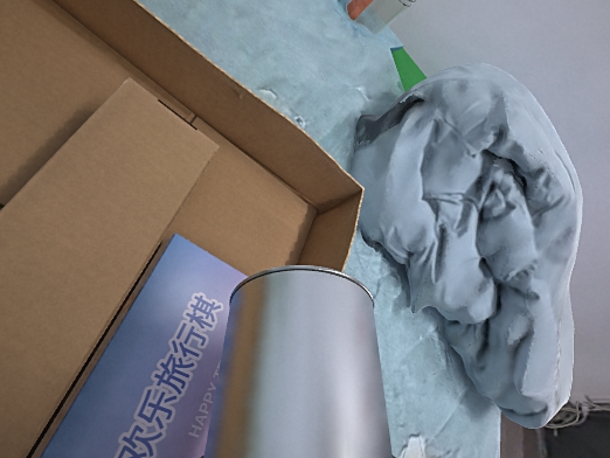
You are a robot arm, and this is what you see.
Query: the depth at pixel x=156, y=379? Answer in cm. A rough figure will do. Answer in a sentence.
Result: The depth is 24 cm.
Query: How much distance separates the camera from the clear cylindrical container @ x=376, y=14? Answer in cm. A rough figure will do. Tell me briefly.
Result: Maybe 63 cm.
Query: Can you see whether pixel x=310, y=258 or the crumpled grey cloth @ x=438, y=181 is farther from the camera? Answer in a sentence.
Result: The crumpled grey cloth @ x=438, y=181 is the more distant one.
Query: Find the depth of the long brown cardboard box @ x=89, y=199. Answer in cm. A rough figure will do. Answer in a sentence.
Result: The camera is 22 cm from the long brown cardboard box @ x=89, y=199.
